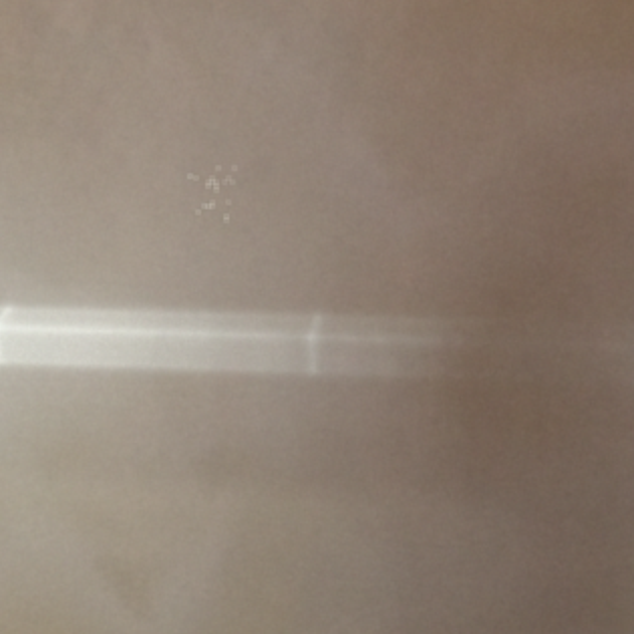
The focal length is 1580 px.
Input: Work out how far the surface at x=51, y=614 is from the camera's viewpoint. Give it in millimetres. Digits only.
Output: 134
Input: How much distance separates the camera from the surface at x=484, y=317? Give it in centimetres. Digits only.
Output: 11.4
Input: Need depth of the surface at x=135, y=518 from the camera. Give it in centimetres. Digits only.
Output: 12.8
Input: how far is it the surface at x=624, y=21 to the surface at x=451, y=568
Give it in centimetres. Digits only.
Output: 4.7
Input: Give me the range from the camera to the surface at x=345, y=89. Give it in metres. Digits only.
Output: 0.107
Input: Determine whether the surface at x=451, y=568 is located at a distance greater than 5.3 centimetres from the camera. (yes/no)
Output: Yes.
